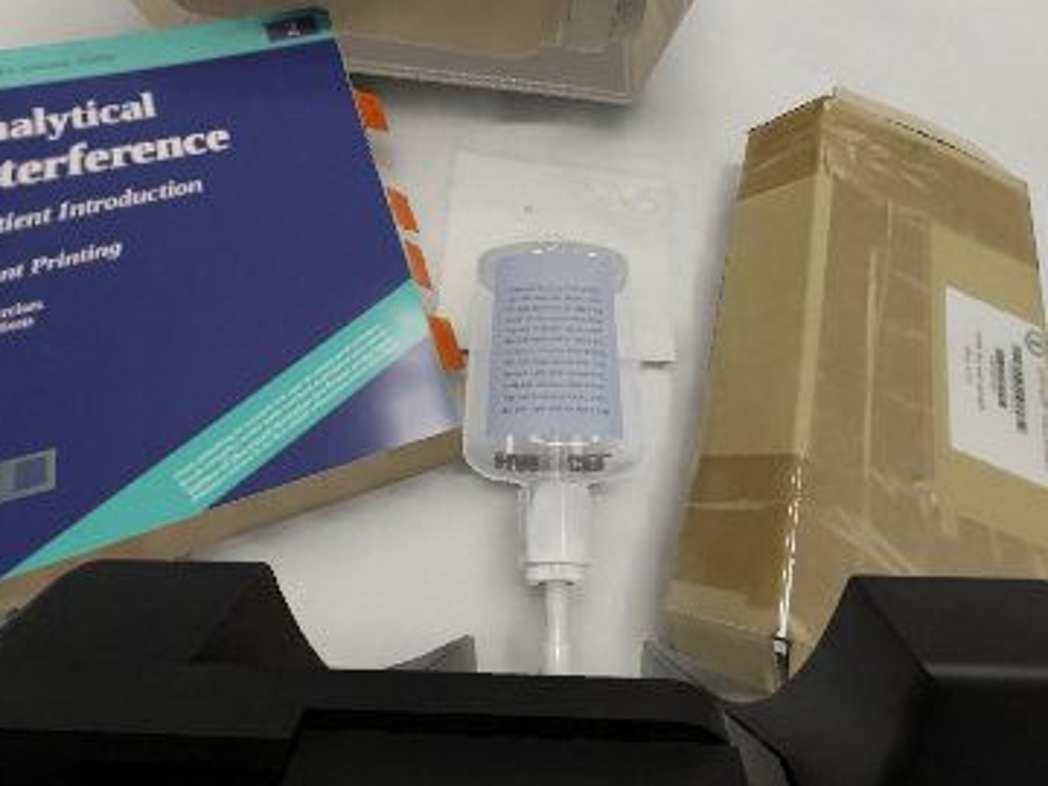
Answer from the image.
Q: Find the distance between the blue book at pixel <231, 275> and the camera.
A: 214mm.
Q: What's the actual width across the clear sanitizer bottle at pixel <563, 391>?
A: 69mm.
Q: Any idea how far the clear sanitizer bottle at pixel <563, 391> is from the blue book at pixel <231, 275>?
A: 140mm.
